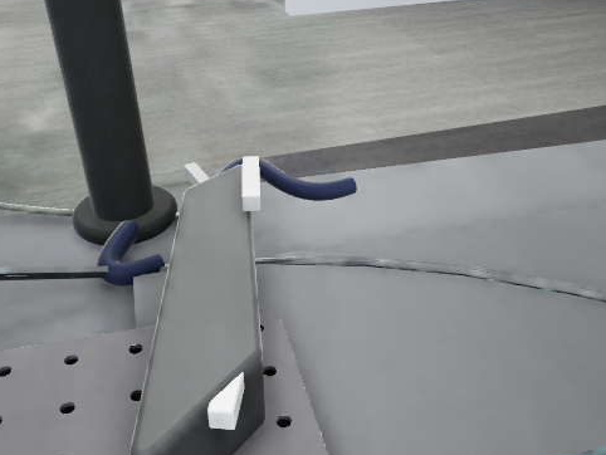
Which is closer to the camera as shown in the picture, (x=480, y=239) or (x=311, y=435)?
(x=311, y=435)

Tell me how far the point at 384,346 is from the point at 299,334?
36 millimetres

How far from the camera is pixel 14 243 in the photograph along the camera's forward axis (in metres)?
0.34

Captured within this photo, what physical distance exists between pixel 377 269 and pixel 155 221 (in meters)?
0.13

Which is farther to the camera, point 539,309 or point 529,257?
point 529,257

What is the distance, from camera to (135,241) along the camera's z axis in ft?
1.11

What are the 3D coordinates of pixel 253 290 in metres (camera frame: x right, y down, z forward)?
(-0.018, 0.024, 0.231)

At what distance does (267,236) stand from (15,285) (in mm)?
132

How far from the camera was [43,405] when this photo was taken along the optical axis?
229mm

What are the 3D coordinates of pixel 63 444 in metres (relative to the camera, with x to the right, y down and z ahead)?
(-0.083, 0.075, 0.214)

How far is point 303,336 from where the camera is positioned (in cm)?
26.7

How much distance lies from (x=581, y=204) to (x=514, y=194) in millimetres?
39

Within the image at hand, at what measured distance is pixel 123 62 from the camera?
305 mm

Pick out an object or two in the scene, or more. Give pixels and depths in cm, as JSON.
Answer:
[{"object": "dark grey bar", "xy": [215, 420], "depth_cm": 18.6}]

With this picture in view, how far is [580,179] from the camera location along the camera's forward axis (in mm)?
406

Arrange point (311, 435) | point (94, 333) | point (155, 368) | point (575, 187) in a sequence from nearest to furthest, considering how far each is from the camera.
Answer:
point (155, 368), point (311, 435), point (94, 333), point (575, 187)

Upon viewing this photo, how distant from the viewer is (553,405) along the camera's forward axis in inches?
9.28

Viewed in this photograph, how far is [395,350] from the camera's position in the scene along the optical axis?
0.854 ft
